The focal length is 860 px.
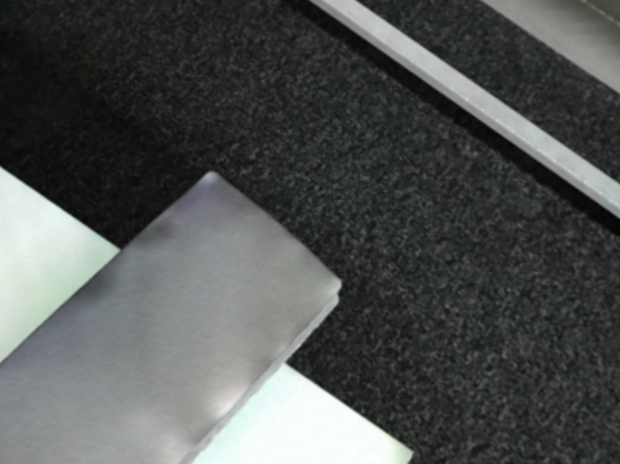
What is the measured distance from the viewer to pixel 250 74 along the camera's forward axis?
1155 mm

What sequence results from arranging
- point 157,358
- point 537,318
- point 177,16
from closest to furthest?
point 157,358, point 537,318, point 177,16

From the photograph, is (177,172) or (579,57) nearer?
(177,172)

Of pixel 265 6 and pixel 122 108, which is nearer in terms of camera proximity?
pixel 122 108

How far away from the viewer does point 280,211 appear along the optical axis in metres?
1.094

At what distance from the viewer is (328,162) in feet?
3.693

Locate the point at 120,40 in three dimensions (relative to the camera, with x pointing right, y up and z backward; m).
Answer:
(-0.256, 0.259, -1.148)

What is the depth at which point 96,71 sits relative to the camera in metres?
1.128

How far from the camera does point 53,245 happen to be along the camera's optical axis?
30.6cm

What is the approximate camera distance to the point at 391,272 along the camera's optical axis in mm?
1084

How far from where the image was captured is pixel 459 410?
1036mm

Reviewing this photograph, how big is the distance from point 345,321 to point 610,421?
13.44 inches

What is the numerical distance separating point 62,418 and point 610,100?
3.670 feet

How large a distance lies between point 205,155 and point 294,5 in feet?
0.869

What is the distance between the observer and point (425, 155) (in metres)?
1.146

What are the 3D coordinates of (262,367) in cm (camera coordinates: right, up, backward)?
(-1.4, -3.9, -24.3)

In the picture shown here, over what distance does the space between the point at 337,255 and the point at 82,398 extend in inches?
33.65
